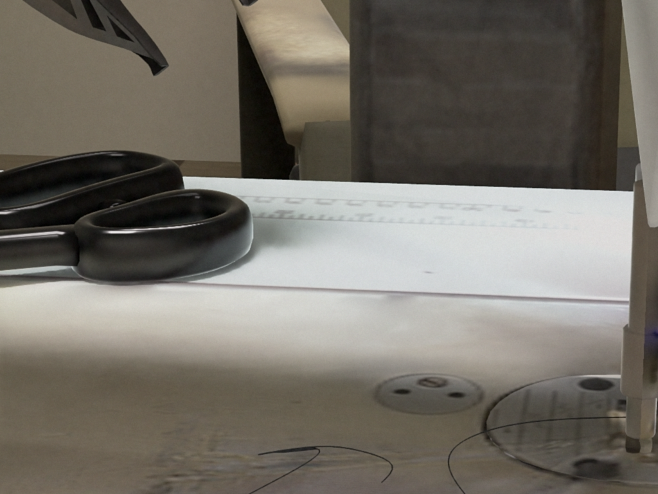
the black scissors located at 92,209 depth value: 593 millimetres
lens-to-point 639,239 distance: 427 millimetres
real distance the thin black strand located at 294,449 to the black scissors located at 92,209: 173 millimetres
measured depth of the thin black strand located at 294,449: 441 millimetres
